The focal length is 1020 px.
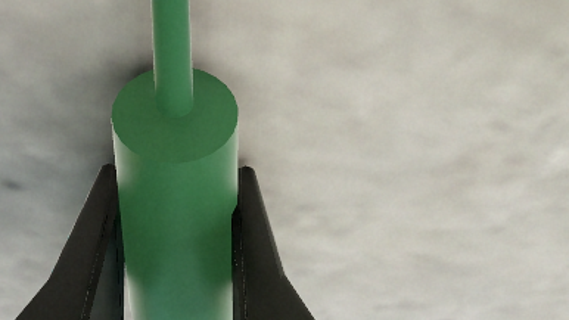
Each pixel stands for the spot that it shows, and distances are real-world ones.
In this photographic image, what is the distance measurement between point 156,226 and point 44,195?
3.2cm

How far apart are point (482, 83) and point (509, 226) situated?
3.9cm

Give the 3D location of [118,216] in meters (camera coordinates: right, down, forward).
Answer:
(-0.025, 0.008, 0.152)

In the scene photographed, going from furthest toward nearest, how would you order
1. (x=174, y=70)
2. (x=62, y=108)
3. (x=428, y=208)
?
1. (x=428, y=208)
2. (x=62, y=108)
3. (x=174, y=70)

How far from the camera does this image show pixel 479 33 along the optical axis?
13.7cm

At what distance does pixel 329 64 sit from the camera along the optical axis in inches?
5.57

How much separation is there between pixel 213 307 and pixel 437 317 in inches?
2.34

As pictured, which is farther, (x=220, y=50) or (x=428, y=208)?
(x=428, y=208)

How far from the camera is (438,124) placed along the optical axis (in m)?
0.153

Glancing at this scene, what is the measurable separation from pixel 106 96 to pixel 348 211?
0.048 m

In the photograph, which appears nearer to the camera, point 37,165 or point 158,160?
point 158,160

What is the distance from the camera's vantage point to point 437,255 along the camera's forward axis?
184mm

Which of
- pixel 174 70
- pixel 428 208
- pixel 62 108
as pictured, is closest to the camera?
pixel 174 70

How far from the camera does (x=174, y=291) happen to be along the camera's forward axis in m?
0.155

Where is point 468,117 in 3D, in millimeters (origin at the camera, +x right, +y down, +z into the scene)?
(27, -6, 152)

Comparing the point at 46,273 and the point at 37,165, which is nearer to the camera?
the point at 37,165

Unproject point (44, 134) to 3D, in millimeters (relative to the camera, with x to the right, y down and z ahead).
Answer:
(-36, -4, 153)

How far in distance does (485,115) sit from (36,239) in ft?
0.263

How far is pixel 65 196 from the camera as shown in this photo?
0.166 metres

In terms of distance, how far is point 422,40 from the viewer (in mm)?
138

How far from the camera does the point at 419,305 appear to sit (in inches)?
7.85

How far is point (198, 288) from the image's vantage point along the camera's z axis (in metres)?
0.155

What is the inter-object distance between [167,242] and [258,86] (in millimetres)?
26
